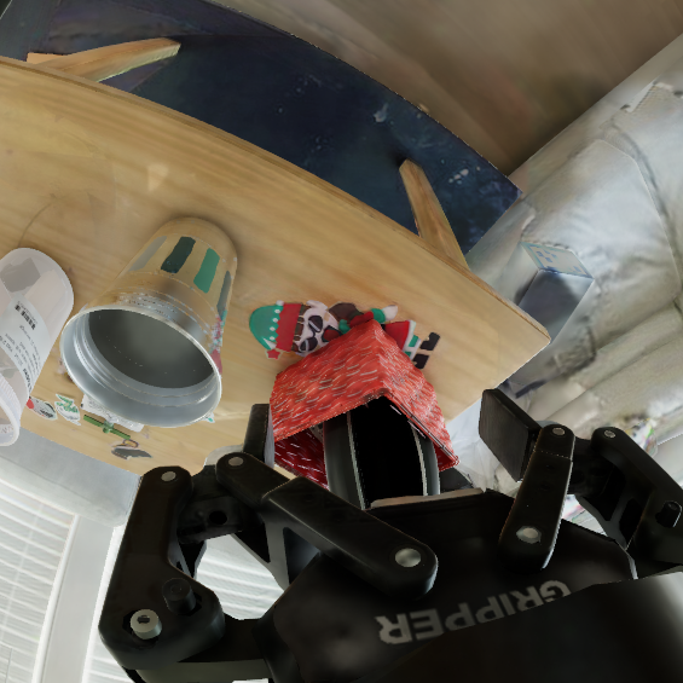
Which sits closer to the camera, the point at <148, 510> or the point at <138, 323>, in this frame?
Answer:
The point at <148, 510> sits closer.
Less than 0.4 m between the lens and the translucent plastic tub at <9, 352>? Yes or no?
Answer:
Yes.
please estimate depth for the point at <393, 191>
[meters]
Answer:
The depth is 0.791 m.
